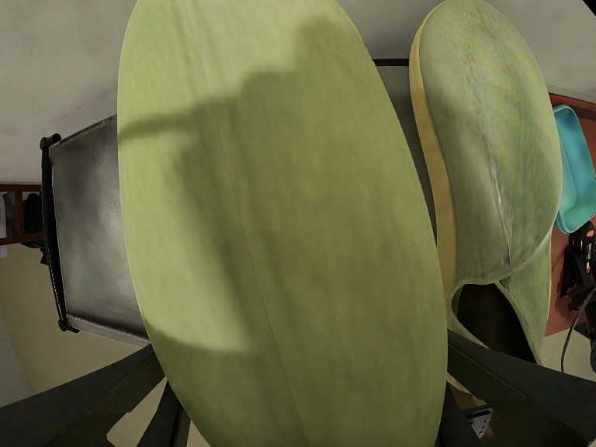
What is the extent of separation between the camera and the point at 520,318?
0.352 ft

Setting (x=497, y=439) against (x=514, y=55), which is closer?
(x=497, y=439)

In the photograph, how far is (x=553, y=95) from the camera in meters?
0.23

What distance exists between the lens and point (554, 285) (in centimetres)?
29.1

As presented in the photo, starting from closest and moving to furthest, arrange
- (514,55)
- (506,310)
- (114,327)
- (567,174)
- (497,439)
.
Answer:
(497,439) → (514,55) → (506,310) → (114,327) → (567,174)

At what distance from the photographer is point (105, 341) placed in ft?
3.15

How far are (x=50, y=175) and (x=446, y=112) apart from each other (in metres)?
0.44

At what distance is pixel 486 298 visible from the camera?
136 mm

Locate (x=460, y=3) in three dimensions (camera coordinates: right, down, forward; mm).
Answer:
(110, -149, 114)

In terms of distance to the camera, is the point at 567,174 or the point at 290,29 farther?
the point at 567,174

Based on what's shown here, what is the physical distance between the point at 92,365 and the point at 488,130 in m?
1.72

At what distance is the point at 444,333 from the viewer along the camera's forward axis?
50mm

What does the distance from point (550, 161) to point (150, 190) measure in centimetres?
18.5

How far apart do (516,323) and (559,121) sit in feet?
1.21

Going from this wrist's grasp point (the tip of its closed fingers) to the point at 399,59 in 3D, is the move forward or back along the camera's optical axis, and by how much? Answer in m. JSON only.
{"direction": "forward", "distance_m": 0.076}

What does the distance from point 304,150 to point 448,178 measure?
133 millimetres

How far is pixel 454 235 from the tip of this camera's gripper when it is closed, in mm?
114

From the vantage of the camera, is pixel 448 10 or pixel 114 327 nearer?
pixel 448 10

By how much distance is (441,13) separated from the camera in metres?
0.12

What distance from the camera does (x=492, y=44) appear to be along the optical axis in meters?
0.10

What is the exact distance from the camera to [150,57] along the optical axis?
0.05m

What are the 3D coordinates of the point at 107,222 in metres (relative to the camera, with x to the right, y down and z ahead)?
(-0.202, -0.001, 0.236)

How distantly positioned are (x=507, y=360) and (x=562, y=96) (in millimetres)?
438

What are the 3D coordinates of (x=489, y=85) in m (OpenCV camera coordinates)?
(0.106, -0.076, 0.108)

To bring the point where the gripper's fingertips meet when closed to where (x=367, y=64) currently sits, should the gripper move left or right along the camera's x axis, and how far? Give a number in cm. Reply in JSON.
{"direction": "right", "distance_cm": 1.6}

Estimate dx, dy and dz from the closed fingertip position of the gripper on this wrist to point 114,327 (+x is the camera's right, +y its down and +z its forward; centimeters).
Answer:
(-20.6, 7.2, 14.3)

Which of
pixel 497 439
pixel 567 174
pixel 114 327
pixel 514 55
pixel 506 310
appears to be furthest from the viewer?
pixel 567 174
